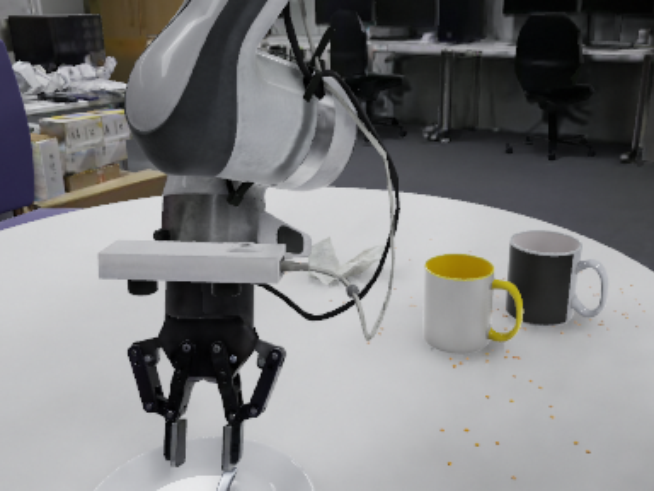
Q: Which is farther out, the white mug @ (452,280) or point (246,9)?
A: white mug @ (452,280)
Q: From the camera, how far is point (166,256)? Answer in metres. Number only.
A: 0.496
Q: need distance the white mug @ (452,280) to point (246,9)
Answer in metres. Number only.
A: 0.449
Q: Distance of point (276,135) from the lens? Answer in metres. Number only.
A: 0.475
Q: Distance of point (246,258) from the lens? Answer in metres. Number only.
A: 0.490
Q: Guess how far point (510,396) is from the lens. Answer in metres. Number only.
A: 0.731
